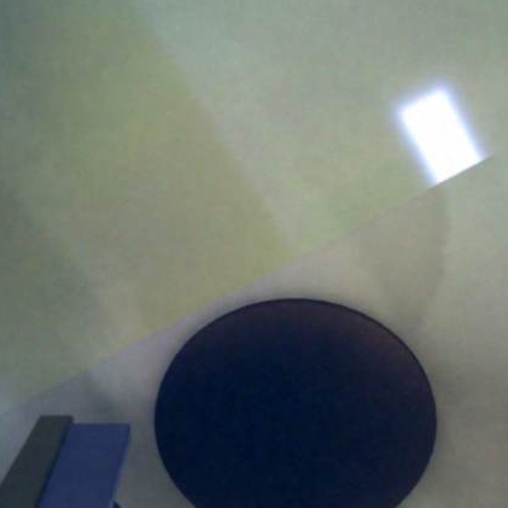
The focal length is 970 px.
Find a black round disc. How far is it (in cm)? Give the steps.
Position in the image: (279, 390)
Edge pixels: (155, 403), (434, 403)
Apparent size = 434 - 155 = 279 px
True size ≈ 4.1 cm
Distance = focal length · true size / apparent size = 970 · 4.1 / 279 = 14.3 cm
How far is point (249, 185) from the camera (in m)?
0.132
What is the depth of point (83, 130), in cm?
12.9
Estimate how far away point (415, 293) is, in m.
0.138
